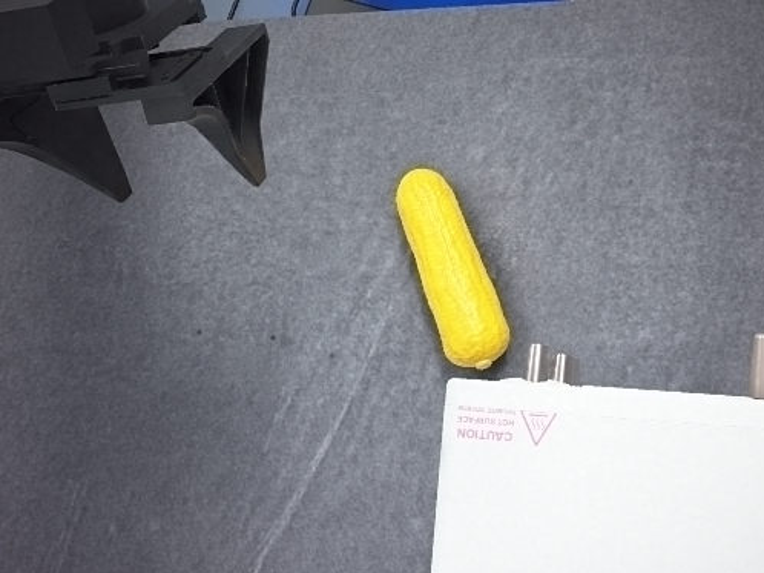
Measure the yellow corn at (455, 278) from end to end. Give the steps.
Real span ≈ 13.2 cm
Edges: (420, 169), (485, 368)
Span in the image = √((485 − 420)² + (368 − 169)²) = 209 px
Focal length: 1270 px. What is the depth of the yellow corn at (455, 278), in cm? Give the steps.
Depth = focal length × real span / span in the image = 1270 × 13.2 / 209 = 80.2 cm
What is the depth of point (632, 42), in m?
0.802
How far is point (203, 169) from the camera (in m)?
0.867
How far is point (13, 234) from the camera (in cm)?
89.9
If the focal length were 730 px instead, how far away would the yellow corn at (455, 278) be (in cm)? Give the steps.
Depth = focal length × real span / span in the image = 730 × 13.2 / 209 = 46.1 cm
